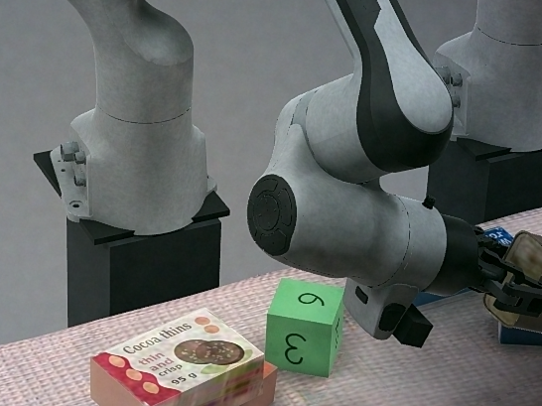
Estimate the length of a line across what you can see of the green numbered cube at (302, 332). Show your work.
Real size ≈ 9.6 cm
Endpoints: (296, 372), (311, 282)
Size in the image = √((311 − 296)² + (372 − 282)²) = 91 px
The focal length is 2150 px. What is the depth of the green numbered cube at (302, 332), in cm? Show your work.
Distance from the camera = focal length × real size / size in the image = 2150 × 9.6 / 91 = 226.8 cm
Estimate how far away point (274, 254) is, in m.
1.91
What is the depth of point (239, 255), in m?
3.73
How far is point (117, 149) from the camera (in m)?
2.44
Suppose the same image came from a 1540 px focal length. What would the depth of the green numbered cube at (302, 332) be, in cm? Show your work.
Distance from the camera = focal length × real size / size in the image = 1540 × 9.6 / 91 = 162.5 cm
